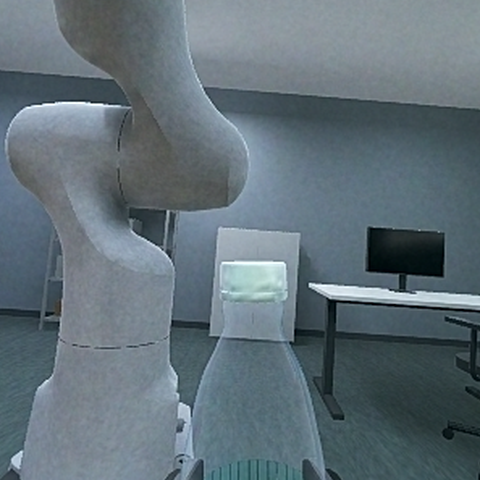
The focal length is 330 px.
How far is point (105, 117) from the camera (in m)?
0.327
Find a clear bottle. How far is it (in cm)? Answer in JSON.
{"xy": [256, 398], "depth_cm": 12.9}
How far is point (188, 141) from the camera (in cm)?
31.5
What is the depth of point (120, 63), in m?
0.274
